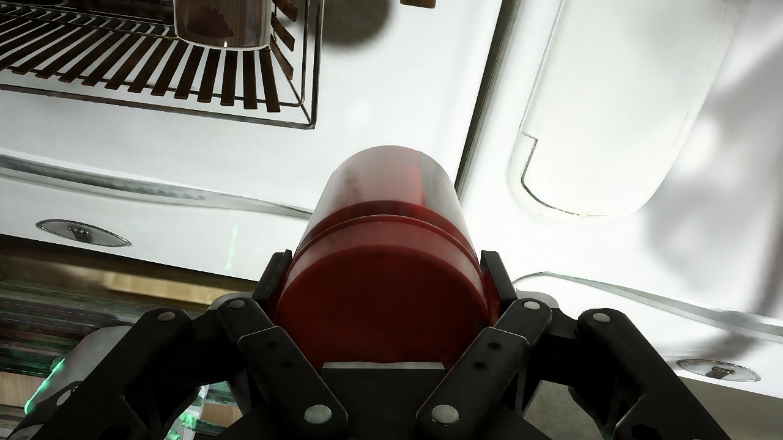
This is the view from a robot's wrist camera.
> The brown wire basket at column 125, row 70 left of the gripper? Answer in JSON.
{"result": true}
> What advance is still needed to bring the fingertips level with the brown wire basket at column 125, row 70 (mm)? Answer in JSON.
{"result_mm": 166}
